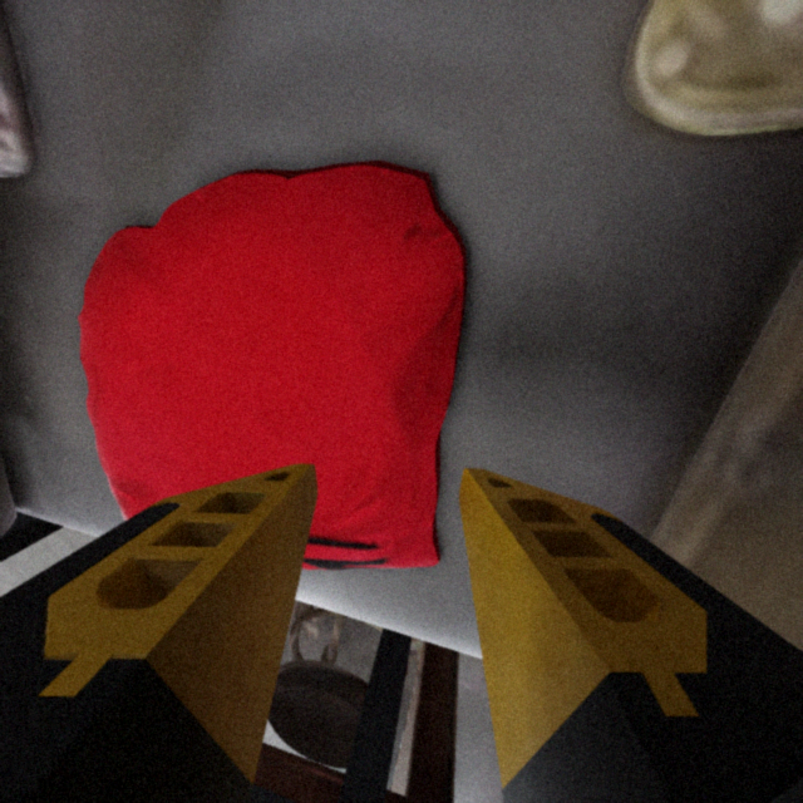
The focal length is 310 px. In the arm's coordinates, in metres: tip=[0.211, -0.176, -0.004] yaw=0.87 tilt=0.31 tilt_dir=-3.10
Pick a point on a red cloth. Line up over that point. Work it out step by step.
Red cloth: pixel (303, 292)
Where the gripper would land: (418, 410)
Error right in the image ≈ -0.058 m
Error up in the image ≈ 0.055 m
Image right, in the arm's axes = (cos(yaw), sin(yaw)) = (cos(0.87), sin(0.87)) = (0.645, 0.764)
Image up, in the arm's axes = (-sin(yaw), cos(yaw)) = (-0.764, 0.645)
Move = error right · image right + error up · image up = -0.058 · (0.645, 0.764) + 0.055 · (-0.764, 0.645) = (-0.079, -0.009) m
Target = tip + move = (0.211, -0.176) + (-0.079, -0.009) = (0.132, -0.185) m
Length of the move = √((-0.079)² + (-0.009)²) = 0.080 m
Lined up before moving (within 0.02 m)? 0.080 ≥ 0.02, so no
